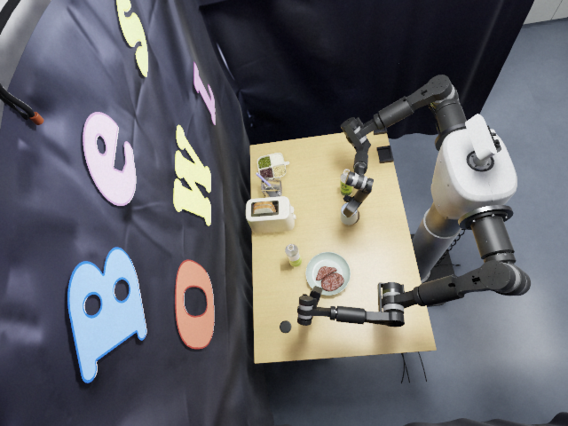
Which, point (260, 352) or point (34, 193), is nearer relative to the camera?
point (34, 193)

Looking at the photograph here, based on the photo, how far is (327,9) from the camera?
75.97 inches

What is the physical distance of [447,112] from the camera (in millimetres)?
1453

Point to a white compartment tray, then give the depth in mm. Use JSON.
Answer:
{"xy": [277, 169], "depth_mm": 2064}

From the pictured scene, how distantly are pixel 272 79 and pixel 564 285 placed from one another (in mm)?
2304

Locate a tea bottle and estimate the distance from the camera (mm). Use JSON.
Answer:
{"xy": [293, 254], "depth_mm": 1661}

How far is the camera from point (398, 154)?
9.457ft

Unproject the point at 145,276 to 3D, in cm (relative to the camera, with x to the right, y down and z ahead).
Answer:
(-39.4, 18.0, 102.0)

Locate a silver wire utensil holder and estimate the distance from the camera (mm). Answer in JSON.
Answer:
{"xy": [267, 193], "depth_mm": 2026}

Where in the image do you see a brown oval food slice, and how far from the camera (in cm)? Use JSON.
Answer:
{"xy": [327, 281], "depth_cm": 174.8}

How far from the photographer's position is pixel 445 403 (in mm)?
2118

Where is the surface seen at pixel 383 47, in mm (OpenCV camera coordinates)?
(598, -992, 2154)

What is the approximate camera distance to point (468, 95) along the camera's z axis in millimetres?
2620

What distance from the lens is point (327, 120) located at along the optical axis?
2.75 m

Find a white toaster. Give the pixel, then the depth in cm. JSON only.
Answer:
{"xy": [285, 211], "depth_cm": 177.4}

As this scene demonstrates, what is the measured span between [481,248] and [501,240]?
69mm

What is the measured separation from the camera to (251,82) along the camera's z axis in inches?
92.03

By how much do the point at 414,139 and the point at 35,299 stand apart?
285.4cm

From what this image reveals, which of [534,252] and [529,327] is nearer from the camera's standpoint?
[529,327]

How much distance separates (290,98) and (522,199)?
1810 mm

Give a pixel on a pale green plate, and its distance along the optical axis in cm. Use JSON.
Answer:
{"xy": [343, 264], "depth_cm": 178.1}

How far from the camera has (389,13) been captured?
1954 mm

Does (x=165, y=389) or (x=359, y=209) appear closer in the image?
(x=165, y=389)
